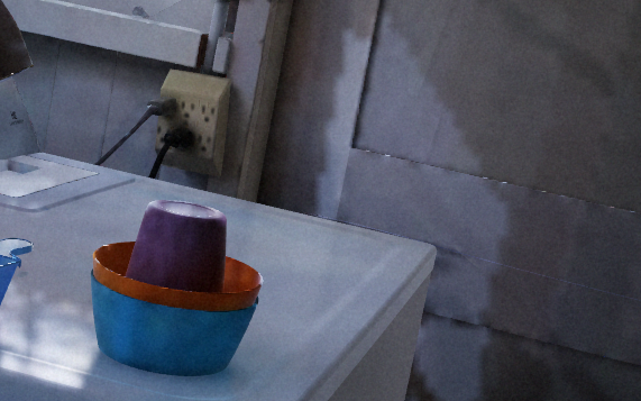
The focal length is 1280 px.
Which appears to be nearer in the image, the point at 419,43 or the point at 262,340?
the point at 262,340

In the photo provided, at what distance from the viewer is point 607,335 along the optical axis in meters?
1.65

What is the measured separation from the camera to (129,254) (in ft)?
3.05

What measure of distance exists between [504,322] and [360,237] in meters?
0.33

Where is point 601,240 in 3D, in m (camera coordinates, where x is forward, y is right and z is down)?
(1.633, 0.359, 0.052)

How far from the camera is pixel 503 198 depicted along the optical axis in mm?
1654

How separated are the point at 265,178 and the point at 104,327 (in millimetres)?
882

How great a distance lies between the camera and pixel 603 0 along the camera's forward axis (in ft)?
5.24

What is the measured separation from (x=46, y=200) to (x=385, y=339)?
14.80 inches

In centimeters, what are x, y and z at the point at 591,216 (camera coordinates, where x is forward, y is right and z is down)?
(163.2, 34.6, 2.0)

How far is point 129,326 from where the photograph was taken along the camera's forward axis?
0.84 meters

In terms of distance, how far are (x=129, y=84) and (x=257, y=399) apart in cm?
97.1

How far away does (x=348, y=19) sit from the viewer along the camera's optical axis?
167.1cm

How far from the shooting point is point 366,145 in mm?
1691

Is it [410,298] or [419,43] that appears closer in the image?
[410,298]

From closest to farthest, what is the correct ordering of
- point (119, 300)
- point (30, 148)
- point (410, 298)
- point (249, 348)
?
point (119, 300)
point (249, 348)
point (410, 298)
point (30, 148)

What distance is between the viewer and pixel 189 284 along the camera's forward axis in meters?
0.86
